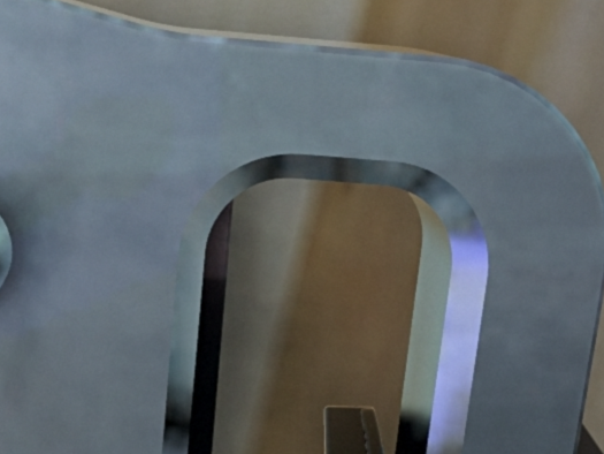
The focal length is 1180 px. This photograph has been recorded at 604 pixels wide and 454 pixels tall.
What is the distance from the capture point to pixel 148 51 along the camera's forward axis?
12.7 cm

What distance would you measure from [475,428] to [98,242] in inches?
1.97

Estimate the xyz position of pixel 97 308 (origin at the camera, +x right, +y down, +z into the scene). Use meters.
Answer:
(-0.023, 0.009, 0.131)

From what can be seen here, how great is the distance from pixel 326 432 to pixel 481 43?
0.071 meters

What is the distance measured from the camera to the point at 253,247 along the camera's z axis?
0.619ft

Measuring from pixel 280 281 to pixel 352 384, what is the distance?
0.075ft

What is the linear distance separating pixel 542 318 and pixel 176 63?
0.170 ft

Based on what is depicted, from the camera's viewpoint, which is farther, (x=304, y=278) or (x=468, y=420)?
(x=304, y=278)

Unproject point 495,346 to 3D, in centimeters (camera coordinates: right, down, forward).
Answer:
(2.3, 1.4, 13.9)

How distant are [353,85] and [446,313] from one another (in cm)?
3.0

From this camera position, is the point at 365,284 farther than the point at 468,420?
Yes

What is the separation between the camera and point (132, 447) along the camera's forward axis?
0.135 meters

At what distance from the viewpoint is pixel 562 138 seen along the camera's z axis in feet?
0.445

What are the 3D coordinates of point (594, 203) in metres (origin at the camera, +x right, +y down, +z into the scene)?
(0.033, -0.003, 0.138)

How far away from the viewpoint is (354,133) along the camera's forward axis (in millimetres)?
132

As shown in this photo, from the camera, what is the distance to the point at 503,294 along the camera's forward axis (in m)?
0.138

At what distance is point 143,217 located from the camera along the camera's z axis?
0.427 ft

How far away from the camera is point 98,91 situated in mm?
127

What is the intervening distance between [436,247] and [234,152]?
0.102 ft

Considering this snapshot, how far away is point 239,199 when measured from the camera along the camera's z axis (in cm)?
18.6

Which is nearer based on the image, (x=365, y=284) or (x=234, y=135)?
(x=234, y=135)
